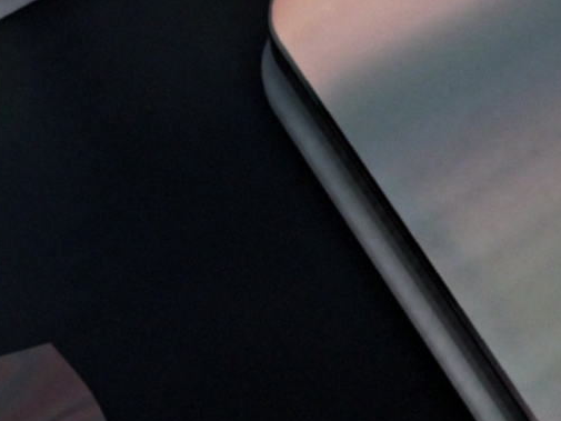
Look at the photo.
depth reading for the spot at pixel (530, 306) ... 10 inches.
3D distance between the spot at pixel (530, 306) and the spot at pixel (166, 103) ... 4 inches.
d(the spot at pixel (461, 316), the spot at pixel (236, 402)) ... 2 inches.
